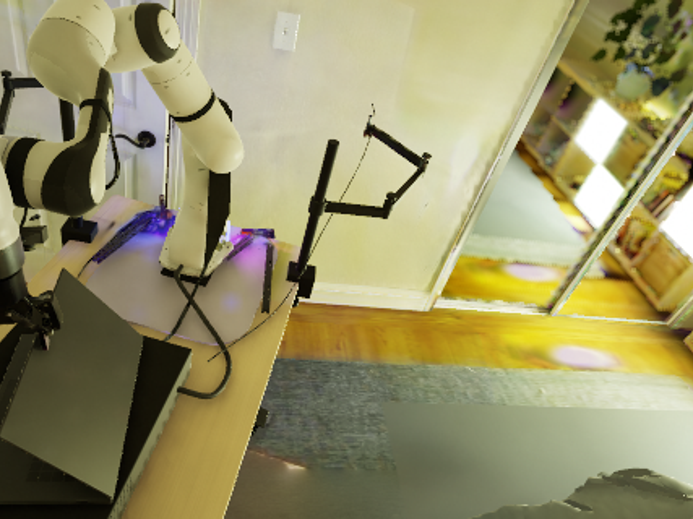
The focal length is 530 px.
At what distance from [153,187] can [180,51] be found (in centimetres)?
102.6

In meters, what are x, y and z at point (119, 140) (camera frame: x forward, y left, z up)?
(1.878, 0.827, 0.433)

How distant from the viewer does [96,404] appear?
0.876 metres

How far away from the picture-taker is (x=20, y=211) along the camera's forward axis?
2089 mm

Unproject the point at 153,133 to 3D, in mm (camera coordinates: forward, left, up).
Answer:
(1861, 695, 450)

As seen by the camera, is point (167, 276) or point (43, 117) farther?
point (43, 117)

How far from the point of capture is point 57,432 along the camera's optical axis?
0.776 metres

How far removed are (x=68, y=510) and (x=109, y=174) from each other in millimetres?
1434

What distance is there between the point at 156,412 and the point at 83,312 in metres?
0.232

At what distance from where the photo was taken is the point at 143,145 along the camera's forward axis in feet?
6.012

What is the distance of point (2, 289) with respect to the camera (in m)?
0.695

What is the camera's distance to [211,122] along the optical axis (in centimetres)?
116.9

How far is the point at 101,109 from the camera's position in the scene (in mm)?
760

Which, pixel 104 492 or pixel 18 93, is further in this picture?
pixel 18 93

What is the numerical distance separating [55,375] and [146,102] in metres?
1.233

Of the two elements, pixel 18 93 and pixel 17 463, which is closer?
pixel 17 463

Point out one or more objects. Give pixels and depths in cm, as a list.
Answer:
- laptop [54, 443]: 76.3 cm
- light switch plate [283, 39]: 184.7 cm

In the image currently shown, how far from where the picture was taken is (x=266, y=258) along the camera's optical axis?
149.7 centimetres
